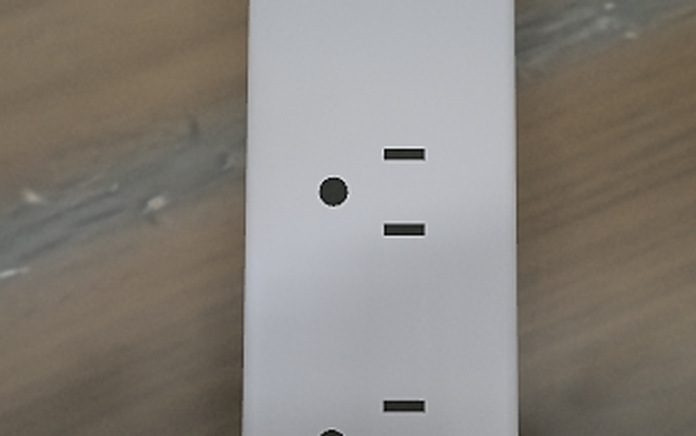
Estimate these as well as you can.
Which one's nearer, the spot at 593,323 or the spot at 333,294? the spot at 333,294
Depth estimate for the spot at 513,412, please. 14.2 cm
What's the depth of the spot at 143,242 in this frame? 19.5 cm
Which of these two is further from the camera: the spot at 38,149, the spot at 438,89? the spot at 38,149
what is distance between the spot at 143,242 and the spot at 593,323 10.1 cm
